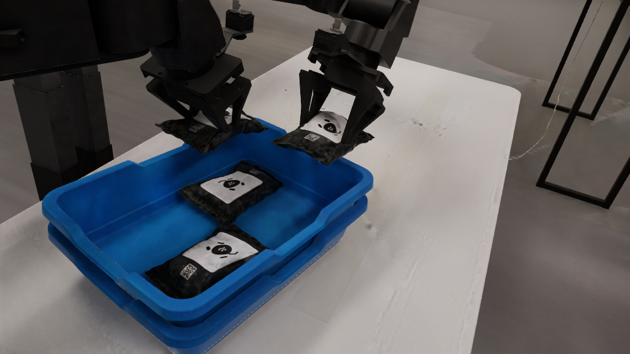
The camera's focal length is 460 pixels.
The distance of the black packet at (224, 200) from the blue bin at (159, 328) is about 21.4 centimetres.
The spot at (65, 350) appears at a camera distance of 45.9 centimetres.
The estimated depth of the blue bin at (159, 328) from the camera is 40.3 centimetres.
